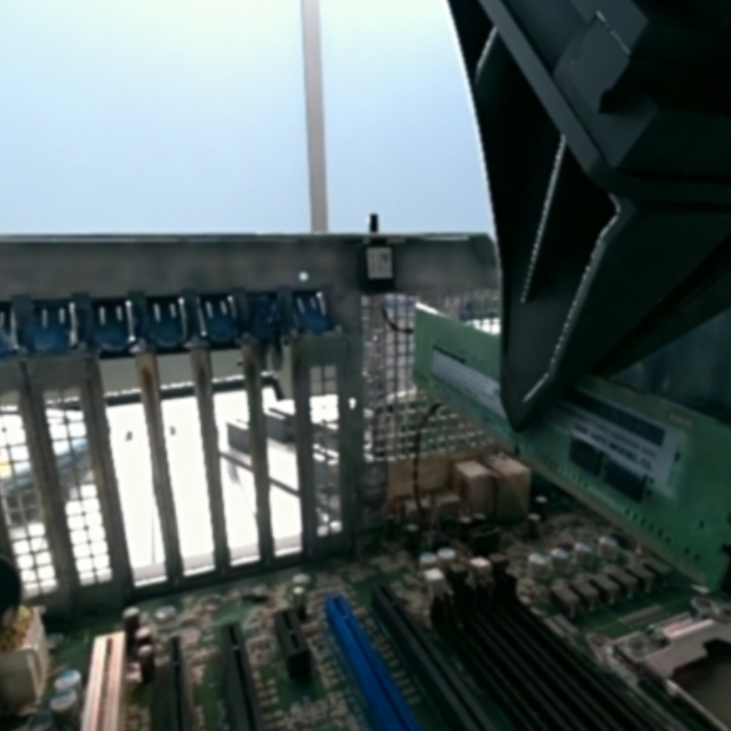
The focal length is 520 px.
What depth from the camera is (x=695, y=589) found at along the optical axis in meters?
0.219

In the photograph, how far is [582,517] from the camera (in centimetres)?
28.4

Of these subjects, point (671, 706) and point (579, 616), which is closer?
point (671, 706)

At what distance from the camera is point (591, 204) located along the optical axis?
106mm

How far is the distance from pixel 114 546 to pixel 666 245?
0.716 ft

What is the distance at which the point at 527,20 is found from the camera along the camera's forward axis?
85mm

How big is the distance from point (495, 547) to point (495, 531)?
12 mm

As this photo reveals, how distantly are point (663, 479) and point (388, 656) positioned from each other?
0.129 metres

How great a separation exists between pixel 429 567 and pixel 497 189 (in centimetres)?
16.6

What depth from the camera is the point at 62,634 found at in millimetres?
198

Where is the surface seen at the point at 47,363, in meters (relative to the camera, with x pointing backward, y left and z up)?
(-0.191, 0.115, -0.001)

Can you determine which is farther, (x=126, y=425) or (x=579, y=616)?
(x=126, y=425)

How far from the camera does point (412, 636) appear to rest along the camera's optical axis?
17.9 cm

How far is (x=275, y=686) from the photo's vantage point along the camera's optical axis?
171 mm

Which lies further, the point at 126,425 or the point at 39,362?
the point at 126,425

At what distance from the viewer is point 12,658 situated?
0.159 metres

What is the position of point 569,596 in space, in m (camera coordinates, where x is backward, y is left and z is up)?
(-0.205, -0.083, -0.094)

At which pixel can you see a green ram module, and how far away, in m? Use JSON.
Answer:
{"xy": [636, 439], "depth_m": 0.107}
